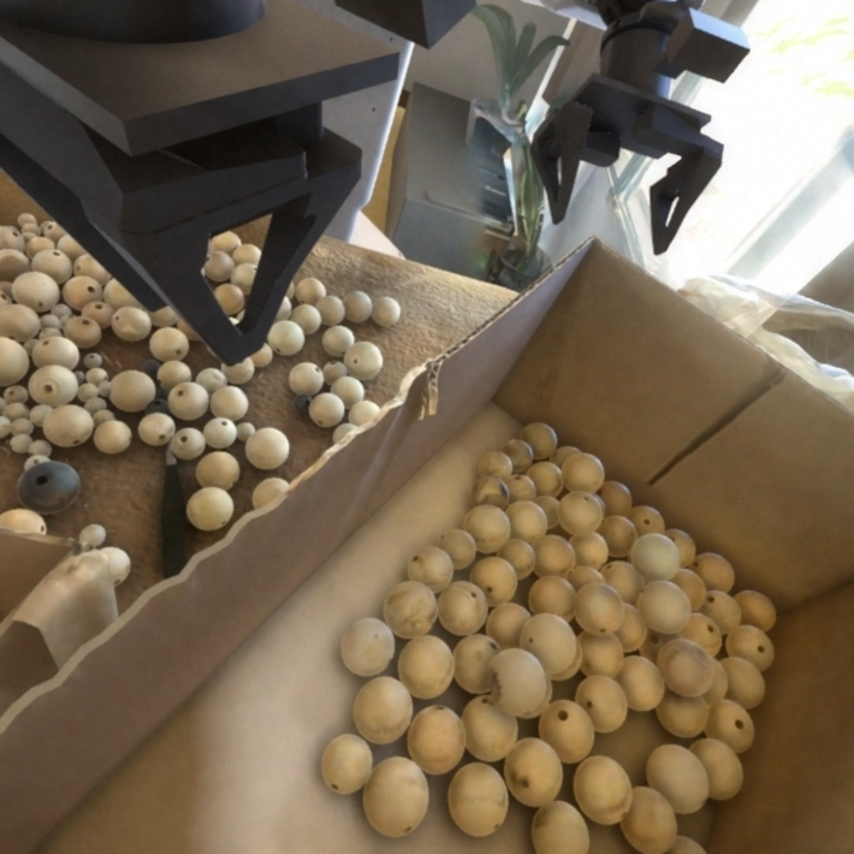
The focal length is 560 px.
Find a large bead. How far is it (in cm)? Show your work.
Pixel: (594, 783)
Opposite edges: (573, 789), (631, 789)
Size in pixels = 631 − 573 = 58 px
Real size ≈ 2.8 cm
Depth = focal length × real size / size in pixels = 560 × 2.8 / 58 = 27.0 cm
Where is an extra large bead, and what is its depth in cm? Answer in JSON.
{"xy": [668, 776], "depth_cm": 29.4}
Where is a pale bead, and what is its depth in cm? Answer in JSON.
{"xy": [1, 371], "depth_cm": 32.7}
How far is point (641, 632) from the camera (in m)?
0.343
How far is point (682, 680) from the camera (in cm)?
31.4
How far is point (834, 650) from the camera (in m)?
0.329
